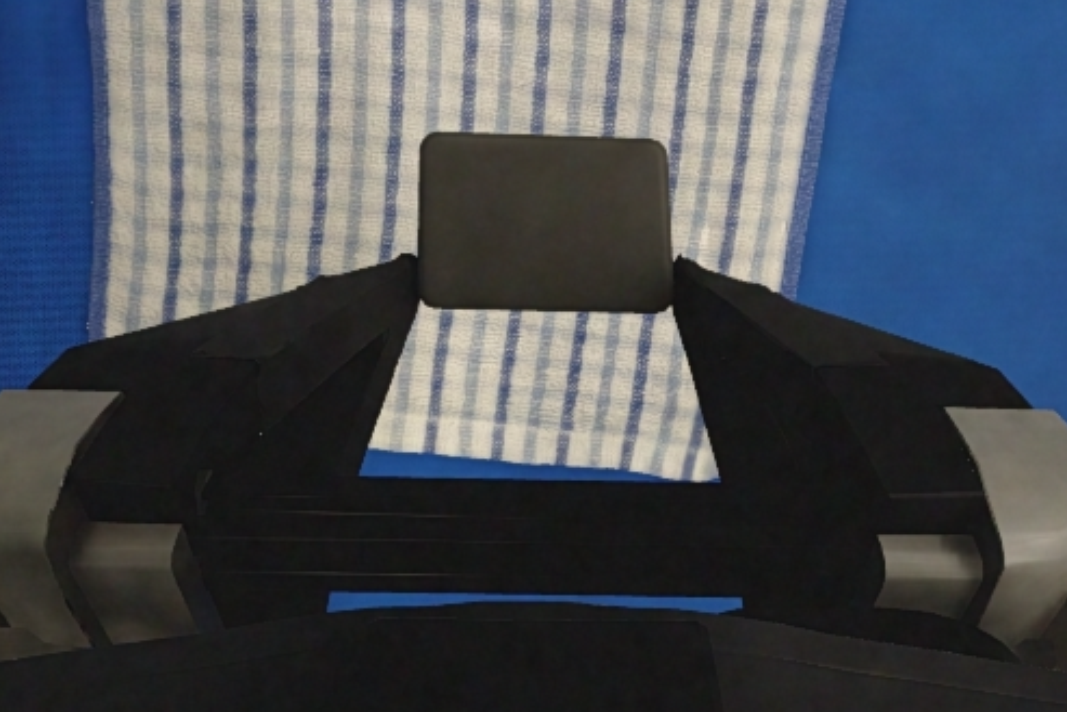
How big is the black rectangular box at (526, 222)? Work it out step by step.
True size ≈ 5.4 cm
Edges: (418, 220), (670, 225)
Apparent size = sqrt((670 - 418)^2 + (225 - 220)^2) = 252 px
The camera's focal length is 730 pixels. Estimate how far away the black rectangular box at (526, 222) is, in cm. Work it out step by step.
Depth = focal length * true size / apparent size = 730 * 5.4 / 252 = 15.6 cm
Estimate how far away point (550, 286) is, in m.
0.157
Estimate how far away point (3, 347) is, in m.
0.294
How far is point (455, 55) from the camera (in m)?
0.274
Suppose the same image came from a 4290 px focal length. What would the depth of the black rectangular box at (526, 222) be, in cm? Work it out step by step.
Depth = focal length * true size / apparent size = 4290 * 5.4 / 252 = 91.9 cm
